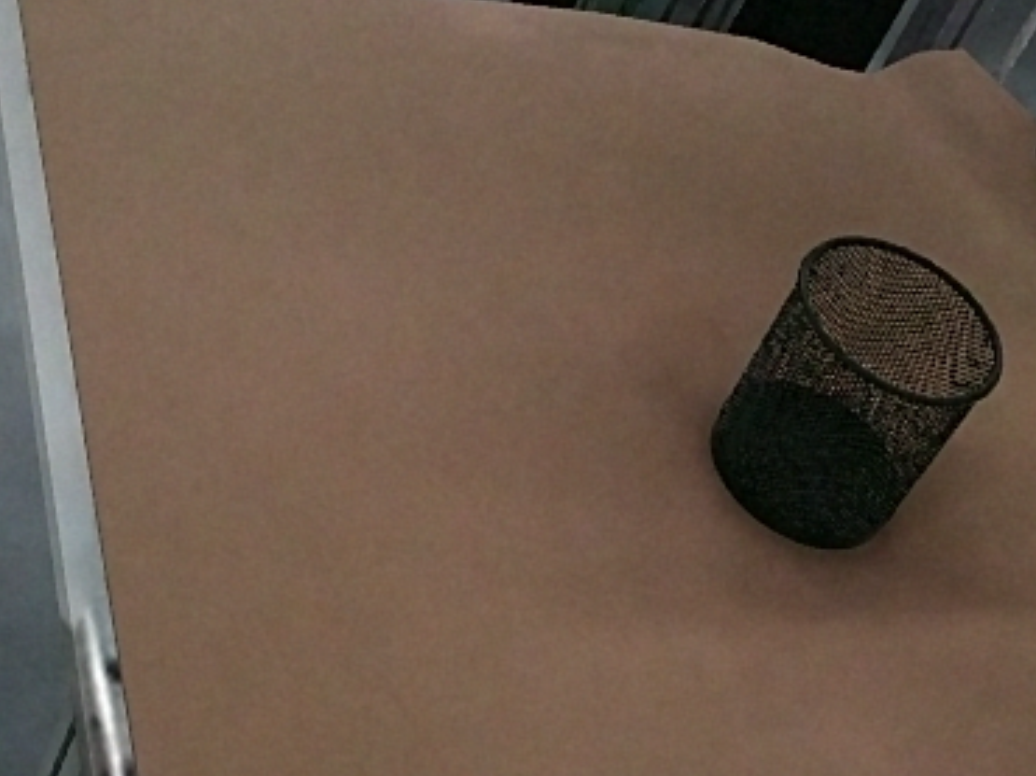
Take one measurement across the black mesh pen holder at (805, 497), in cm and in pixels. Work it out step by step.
True size ~ 8.1 cm
Edge pixels: (769, 330), (932, 459)
Size in pixels = sqrt((932 - 769)**2 + (459 - 330)**2) = 208 px
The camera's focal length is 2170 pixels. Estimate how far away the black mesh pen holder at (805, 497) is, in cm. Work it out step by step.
Distance from the camera = focal length * true size / size in pixels = 2170 * 8.1 / 208 = 84.5 cm
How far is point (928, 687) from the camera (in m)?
0.848
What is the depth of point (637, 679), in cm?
79.2
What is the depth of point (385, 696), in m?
0.743
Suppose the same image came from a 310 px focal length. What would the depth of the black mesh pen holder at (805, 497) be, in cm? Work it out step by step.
Distance from the camera = focal length * true size / size in pixels = 310 * 8.1 / 208 = 12.1 cm
